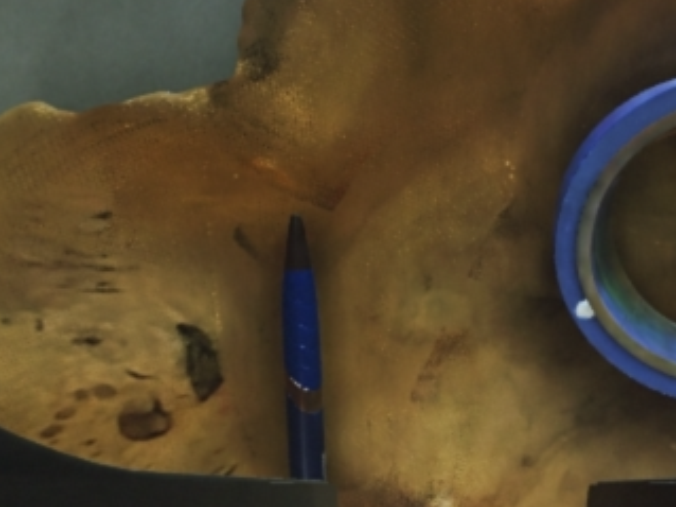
The depth of pixel (310, 145) is 0.162 metres.
Pixel (85, 92) sits 0.198 metres from the camera.
The distance between the lens and pixel (232, 213) is 0.174 metres.
